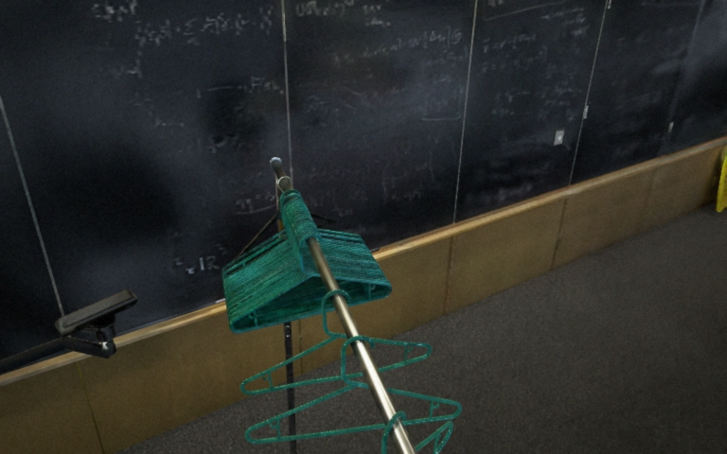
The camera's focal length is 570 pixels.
Operator: In this picture, how far from the camera is the green hanger at x=448, y=423, in m? Leave out the unit.
Robot: 1.1
Operator: Identify the one closer to the camera: point x=309, y=240 or point x=364, y=373.
Robot: point x=364, y=373
Operator: Need the farther of point x=275, y=305 and point x=347, y=323 from the camera.
Robot: point x=275, y=305
Operator: Please report the distance between the lens and point x=343, y=266. Give it in m. Leave out the unit.
Robot: 1.5
Operator: is point x=256, y=323 closer than 0.7 m to the camera
Robot: No
Operator: How far is point x=345, y=285 from where the picture was taken, in m? Leave out the unit.
Robot: 1.5
